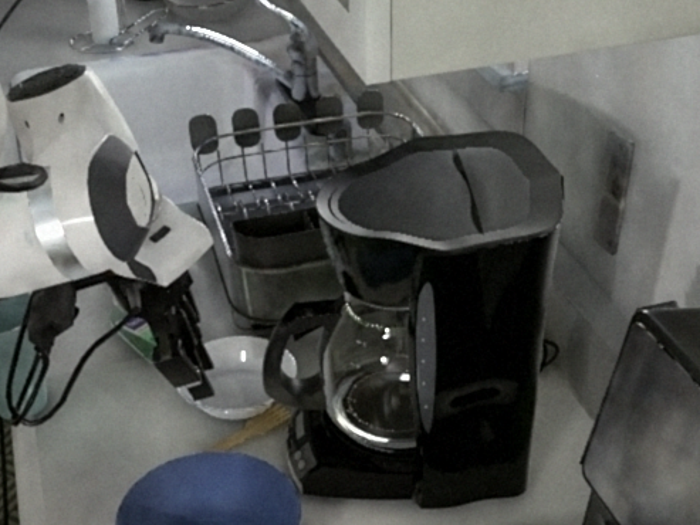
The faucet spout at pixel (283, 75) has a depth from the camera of 182.3 cm.
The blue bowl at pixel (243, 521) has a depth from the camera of 105.3 cm.
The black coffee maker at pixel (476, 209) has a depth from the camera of 94.8 cm.
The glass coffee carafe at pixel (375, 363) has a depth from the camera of 101.0 cm.
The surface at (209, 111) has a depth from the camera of 209.4 cm.
